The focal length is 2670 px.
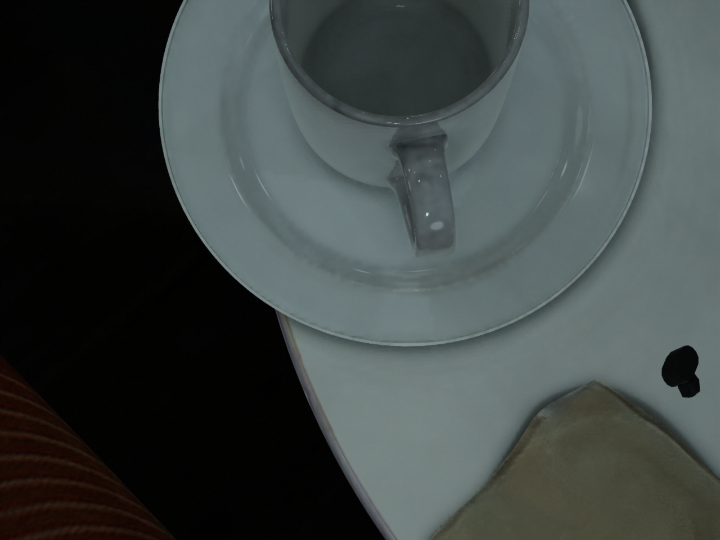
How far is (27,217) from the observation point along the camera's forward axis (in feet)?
5.902

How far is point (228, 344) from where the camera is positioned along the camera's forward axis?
178.4 centimetres

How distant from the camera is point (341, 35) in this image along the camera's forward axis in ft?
3.426

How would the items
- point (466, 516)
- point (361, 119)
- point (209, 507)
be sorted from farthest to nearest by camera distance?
point (209, 507) → point (466, 516) → point (361, 119)

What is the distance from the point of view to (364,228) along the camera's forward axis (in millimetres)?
1038

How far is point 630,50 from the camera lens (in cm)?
103.8

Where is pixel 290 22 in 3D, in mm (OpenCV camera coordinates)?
(-26, -91, 984)

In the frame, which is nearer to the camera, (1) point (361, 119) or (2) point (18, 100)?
(1) point (361, 119)

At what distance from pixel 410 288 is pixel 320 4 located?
114 mm

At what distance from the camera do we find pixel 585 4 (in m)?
1.043

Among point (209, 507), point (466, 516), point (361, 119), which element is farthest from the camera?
point (209, 507)

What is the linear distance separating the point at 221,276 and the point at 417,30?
2.501 feet

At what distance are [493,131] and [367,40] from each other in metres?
0.061

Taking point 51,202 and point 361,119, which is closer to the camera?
point 361,119

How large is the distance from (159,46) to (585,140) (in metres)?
0.822

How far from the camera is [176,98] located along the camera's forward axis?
1036mm

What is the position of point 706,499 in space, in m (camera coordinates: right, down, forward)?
(0.131, 0.087, 1.015)

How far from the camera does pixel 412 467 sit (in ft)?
3.356

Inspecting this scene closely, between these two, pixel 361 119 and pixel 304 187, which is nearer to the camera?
pixel 361 119

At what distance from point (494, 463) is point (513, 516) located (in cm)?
2.3

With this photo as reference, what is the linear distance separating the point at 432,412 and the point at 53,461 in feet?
1.078

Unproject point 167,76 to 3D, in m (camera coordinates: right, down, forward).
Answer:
(-0.075, -0.075, 1.037)

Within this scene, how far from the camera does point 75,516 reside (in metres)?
1.287
